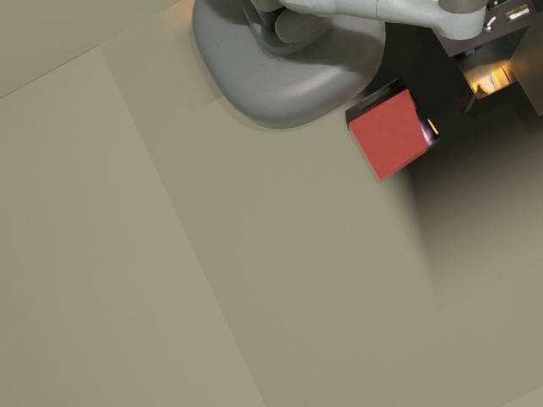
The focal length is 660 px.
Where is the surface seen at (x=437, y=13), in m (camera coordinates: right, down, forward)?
(0.323, -0.372, 1.293)

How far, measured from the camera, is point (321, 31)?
1.952m

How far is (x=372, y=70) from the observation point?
6.715ft

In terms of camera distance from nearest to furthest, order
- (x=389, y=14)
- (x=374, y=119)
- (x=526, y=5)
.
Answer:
(x=389, y=14) → (x=526, y=5) → (x=374, y=119)

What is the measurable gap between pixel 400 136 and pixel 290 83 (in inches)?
15.42

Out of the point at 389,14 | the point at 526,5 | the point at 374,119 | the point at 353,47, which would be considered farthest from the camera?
the point at 374,119

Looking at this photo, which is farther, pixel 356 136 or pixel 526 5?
pixel 356 136

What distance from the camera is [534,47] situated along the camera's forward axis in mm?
1603

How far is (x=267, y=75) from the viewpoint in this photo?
200.1cm

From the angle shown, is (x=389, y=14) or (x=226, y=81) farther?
(x=226, y=81)

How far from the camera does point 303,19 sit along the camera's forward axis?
70.00 inches

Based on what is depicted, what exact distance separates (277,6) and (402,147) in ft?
2.032

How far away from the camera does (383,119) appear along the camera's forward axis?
2100 mm

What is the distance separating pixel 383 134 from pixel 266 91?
0.398 m

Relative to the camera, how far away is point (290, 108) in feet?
6.580

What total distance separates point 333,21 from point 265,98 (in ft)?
0.995

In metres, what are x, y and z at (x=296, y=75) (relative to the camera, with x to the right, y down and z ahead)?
(0.075, -0.382, 1.987)

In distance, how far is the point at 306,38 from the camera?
6.366 feet

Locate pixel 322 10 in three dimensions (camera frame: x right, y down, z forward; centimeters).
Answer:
(10.8, -40.7, 140.1)

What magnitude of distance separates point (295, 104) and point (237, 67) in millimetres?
213

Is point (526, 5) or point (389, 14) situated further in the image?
point (526, 5)

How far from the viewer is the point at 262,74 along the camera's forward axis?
2.004 m

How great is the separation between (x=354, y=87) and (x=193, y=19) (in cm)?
55.3
